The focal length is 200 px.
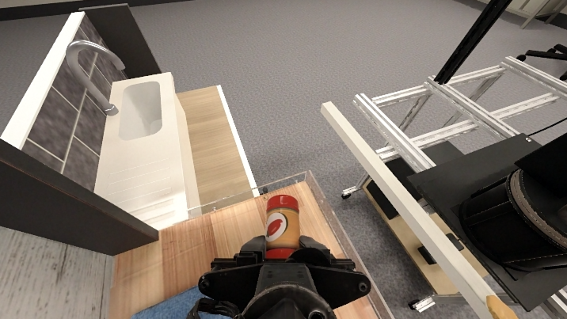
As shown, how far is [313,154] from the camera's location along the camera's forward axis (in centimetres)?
107.7

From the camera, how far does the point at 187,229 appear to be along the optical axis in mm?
241

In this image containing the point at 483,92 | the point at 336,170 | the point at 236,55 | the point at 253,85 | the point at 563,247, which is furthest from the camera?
the point at 236,55

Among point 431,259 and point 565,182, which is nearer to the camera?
point 565,182

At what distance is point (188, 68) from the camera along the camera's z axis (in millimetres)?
1549

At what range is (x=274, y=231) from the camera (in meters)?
0.170

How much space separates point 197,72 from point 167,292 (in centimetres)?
164.5

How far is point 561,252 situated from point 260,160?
0.947m

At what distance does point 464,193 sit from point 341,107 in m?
1.126

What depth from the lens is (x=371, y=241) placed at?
817 millimetres

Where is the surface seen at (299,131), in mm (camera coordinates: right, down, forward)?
(94, -165, 1177)

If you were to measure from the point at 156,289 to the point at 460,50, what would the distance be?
622 millimetres

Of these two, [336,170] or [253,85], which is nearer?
[336,170]

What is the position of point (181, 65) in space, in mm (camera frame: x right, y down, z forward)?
(-827, -760, 1573)

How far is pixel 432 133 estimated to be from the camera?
1.243 feet

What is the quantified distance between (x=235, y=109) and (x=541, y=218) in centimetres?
128.4

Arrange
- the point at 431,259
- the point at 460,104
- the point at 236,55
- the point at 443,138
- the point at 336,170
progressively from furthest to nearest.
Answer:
the point at 236,55 → the point at 336,170 → the point at 431,259 → the point at 460,104 → the point at 443,138

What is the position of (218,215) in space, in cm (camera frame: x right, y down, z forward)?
(-8.6, 7.4, 25.3)

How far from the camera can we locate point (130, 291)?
0.201 meters

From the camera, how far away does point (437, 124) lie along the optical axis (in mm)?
1248

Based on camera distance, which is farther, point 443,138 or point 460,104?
point 460,104

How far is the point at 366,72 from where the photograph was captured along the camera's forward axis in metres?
1.579

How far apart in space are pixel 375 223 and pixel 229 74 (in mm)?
1415
